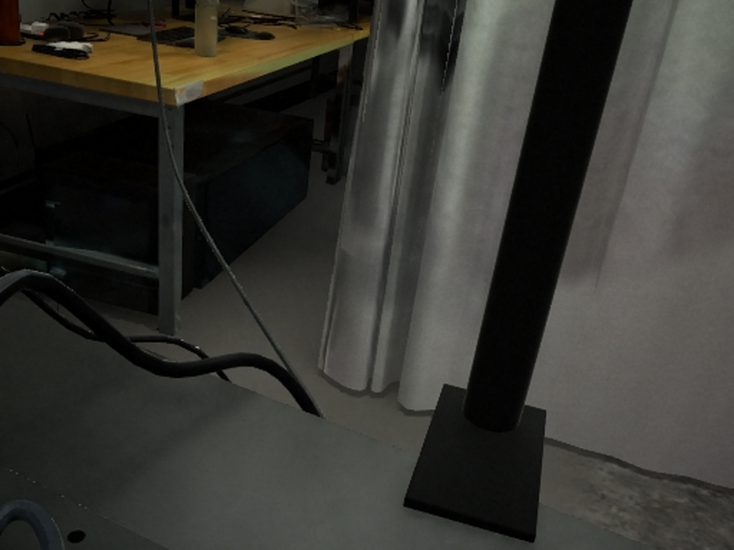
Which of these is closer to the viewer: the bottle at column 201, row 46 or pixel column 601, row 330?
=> pixel column 601, row 330
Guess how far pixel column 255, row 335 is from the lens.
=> about 2.38 m
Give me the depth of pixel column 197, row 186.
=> about 2.46 m
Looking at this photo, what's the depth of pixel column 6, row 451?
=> about 0.34 m
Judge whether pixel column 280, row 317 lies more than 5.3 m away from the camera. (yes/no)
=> no
